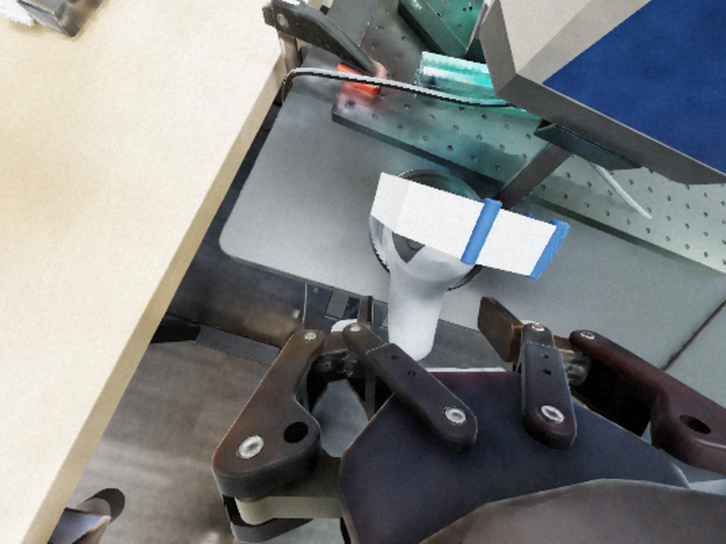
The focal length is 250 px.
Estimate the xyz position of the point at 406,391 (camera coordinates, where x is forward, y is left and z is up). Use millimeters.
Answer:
(70, -13, -34)

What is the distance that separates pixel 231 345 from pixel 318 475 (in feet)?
2.982

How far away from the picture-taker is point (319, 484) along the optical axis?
59 millimetres

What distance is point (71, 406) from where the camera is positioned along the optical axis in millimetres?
189

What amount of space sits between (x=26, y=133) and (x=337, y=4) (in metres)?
0.295

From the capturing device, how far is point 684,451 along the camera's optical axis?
57mm

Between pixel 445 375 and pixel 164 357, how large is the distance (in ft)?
3.430

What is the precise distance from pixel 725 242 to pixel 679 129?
312 mm

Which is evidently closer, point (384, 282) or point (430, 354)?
point (384, 282)

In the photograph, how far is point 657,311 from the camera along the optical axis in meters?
0.235

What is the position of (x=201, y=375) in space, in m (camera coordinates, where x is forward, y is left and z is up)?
(0.860, 0.511, -0.342)

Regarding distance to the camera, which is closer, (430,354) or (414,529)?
(414,529)

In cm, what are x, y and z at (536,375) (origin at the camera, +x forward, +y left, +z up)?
(7.3, -5.5, -3.3)

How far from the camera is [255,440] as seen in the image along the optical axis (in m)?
0.061

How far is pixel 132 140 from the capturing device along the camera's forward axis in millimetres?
237

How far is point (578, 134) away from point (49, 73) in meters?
0.401

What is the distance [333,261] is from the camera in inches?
8.51

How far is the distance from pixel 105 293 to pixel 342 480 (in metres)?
0.241

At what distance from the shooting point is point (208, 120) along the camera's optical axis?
248 millimetres

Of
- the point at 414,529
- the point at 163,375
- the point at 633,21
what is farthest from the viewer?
the point at 163,375

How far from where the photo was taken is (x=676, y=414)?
6.1 centimetres

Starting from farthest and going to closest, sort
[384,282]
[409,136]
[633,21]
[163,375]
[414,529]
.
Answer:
[163,375]
[409,136]
[384,282]
[633,21]
[414,529]
